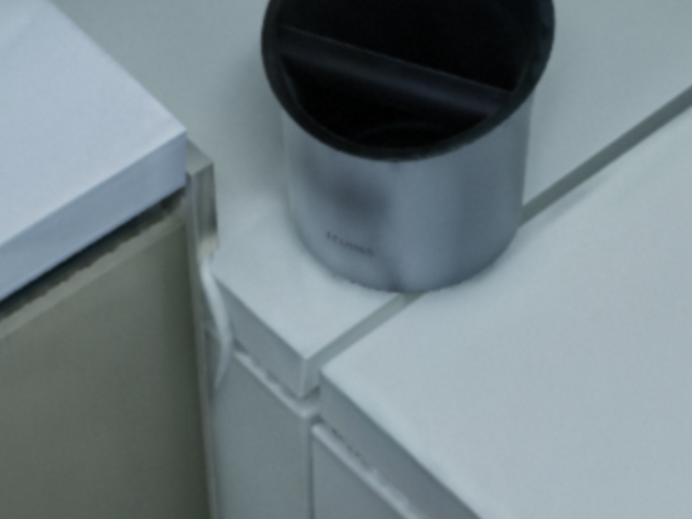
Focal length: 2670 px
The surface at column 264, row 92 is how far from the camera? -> Maybe 5.8 feet.
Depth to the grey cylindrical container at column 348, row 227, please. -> Depth: 5.2 feet.
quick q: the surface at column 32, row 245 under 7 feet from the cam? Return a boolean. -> True
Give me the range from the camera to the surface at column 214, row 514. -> Somewhere near 6.1 feet.
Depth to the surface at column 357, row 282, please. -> Roughly 5.4 feet.
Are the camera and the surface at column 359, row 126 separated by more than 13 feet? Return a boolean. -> False
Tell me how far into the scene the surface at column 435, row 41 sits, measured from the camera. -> Maybe 5.4 feet.
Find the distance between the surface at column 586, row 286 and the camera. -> Around 5.4 feet.
